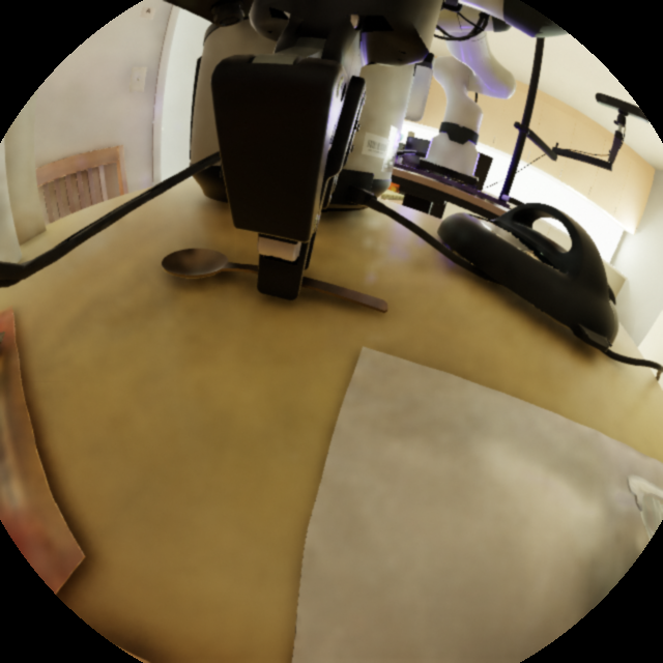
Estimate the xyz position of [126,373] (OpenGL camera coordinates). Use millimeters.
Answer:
(-79, -16, -79)

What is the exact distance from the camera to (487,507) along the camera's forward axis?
0.061m

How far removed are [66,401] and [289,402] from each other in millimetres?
91

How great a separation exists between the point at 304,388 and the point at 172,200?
33.2 centimetres

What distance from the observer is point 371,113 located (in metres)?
0.187

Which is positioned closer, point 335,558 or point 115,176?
point 335,558

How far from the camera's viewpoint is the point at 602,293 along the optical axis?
5.69 inches

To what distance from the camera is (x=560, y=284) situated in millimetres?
153

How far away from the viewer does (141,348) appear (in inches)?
3.55

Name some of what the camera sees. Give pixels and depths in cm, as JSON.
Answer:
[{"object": "cooker lid", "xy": [552, 269], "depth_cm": 16.1}, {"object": "black cable", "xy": [478, 272], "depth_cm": 20.5}, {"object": "utensil", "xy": [211, 259], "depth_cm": 14.4}, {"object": "wooden chair", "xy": [101, 154], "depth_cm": 51.6}]

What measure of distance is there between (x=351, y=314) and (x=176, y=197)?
32.5cm

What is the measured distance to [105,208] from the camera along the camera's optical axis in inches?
9.69

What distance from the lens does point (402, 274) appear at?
0.182m

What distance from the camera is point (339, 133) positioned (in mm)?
75

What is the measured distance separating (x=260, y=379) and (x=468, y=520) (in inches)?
3.38

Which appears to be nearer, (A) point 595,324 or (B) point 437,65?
(A) point 595,324

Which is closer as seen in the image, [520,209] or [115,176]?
[520,209]

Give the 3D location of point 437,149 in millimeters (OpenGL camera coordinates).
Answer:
(300, 513, -576)
